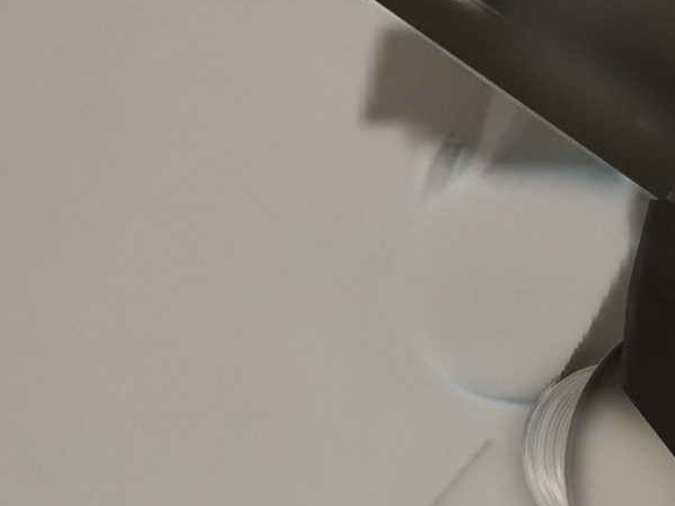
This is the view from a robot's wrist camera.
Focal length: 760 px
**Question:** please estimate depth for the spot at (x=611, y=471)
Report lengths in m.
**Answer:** Approx. 0.112 m.

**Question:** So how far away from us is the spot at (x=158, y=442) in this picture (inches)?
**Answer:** Approx. 9.1 in.

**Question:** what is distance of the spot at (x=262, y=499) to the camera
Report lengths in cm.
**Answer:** Approx. 22.2 cm.

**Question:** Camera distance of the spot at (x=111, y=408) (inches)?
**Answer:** Approx. 9.3 in.

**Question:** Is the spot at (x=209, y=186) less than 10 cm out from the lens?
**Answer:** No.

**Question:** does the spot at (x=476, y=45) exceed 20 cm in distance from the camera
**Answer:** Yes.

